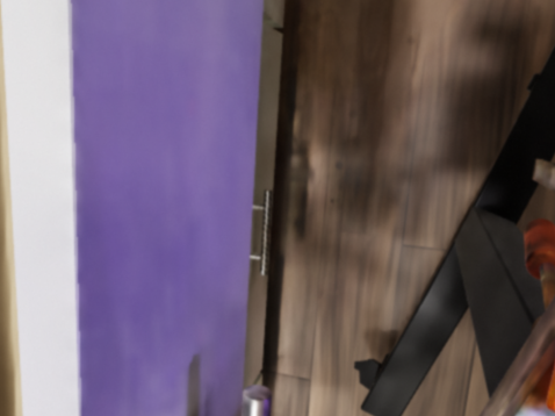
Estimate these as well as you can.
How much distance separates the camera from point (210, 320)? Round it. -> 9in.
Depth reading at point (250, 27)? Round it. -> 10in.
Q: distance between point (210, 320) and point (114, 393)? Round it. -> 3in.
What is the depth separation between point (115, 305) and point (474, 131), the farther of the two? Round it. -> 31in.
